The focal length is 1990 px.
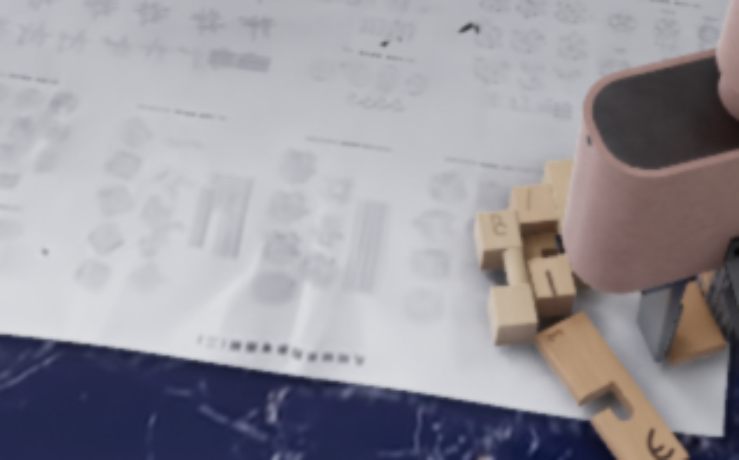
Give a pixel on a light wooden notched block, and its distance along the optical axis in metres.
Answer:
[656, 458], 0.914 metres

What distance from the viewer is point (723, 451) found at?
93.0 cm

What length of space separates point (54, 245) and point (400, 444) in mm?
196

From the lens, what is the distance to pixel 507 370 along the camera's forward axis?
37.29 inches

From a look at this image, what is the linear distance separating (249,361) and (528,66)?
8.94 inches

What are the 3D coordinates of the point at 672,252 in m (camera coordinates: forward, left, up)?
(0.830, -0.127, -0.009)

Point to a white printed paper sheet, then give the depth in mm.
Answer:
(296, 177), 1002 mm

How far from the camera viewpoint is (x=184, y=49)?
104.2cm

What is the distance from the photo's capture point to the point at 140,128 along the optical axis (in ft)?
3.33

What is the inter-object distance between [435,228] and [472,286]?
3.8cm

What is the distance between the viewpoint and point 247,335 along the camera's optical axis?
3.123ft

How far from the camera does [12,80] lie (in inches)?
40.44

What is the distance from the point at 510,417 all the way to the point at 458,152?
0.15 metres

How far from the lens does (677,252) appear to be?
0.83 metres

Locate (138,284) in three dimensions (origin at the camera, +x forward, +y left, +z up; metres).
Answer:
(0.965, 0.110, -0.026)

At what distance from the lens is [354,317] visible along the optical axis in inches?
37.78
